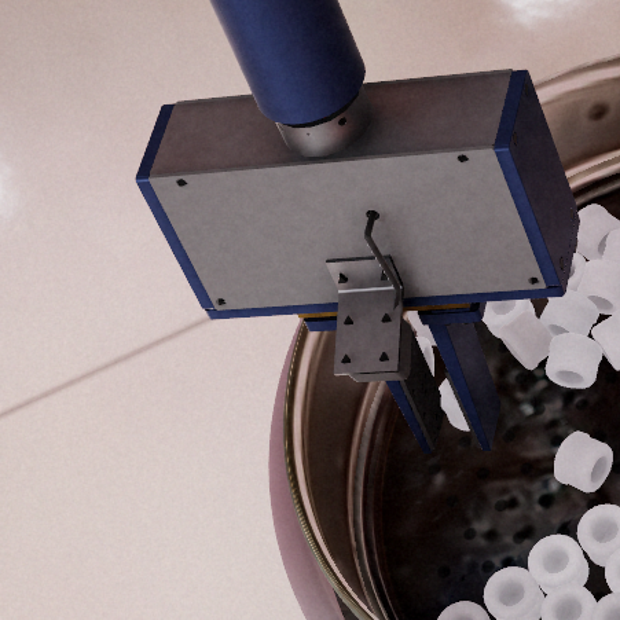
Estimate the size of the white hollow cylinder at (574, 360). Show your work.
Real size ≈ 2.2 cm
Opposite edges: (548, 356), (597, 364)
Apparent size = √((597 - 548)² + (364 - 356)²) = 50 px
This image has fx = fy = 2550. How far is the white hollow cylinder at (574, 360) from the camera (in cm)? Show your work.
Distance from the camera = focal length · real size / apparent size = 2550 · 2.2 / 50 = 112.2 cm
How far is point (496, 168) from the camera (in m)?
0.950
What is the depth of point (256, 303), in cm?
103.4
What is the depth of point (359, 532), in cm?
112.0
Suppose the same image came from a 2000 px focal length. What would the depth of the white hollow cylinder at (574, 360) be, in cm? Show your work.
Distance from the camera = focal length · real size / apparent size = 2000 · 2.2 / 50 = 88.0 cm
